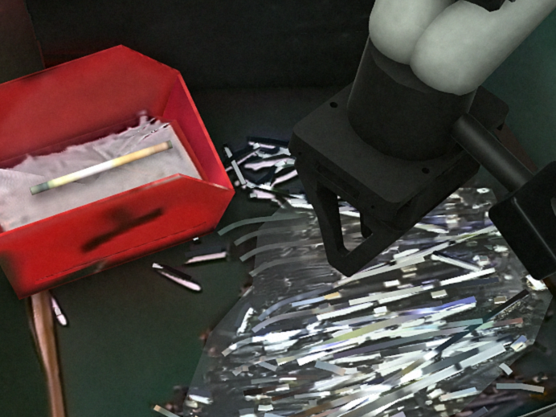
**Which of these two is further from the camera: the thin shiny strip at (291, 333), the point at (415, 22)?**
The thin shiny strip at (291, 333).

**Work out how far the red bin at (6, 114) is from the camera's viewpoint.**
122.4 centimetres.

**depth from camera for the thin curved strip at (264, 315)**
118.8 centimetres.

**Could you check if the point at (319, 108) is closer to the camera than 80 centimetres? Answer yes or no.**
No.

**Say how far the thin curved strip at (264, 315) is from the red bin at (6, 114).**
18.8 centimetres.

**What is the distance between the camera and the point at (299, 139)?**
102.2 centimetres.

